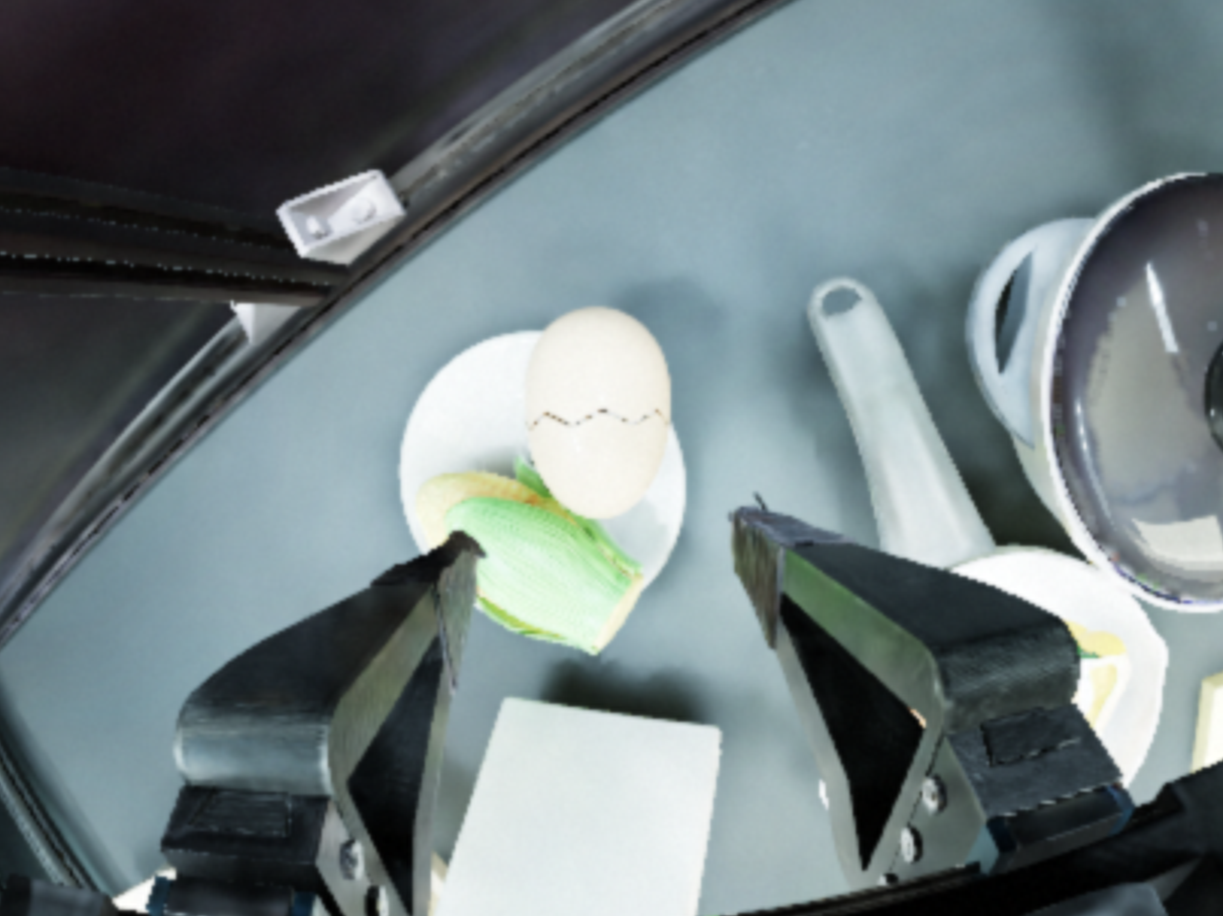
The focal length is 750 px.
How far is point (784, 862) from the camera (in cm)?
25.6
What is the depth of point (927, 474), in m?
0.194
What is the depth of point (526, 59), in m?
0.223
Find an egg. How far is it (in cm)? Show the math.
Location: (578, 462)
Edges: (534, 465), (661, 465)
Apparent size = 661 − 534 = 127 px
Actual size ≈ 3.5 cm
Distance = focal length × actual size ÷ apparent size = 750 × 3.5 ÷ 127 = 20.7 cm
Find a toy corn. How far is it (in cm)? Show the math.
Location: (553, 583)
Edges: (449, 508), (612, 614)
Apparent size = √((612 − 449)² + (614 − 508)²) = 194 px
Actual size ≈ 5.6 cm
Distance = focal length × actual size ÷ apparent size = 750 × 5.6 ÷ 194 = 21.6 cm
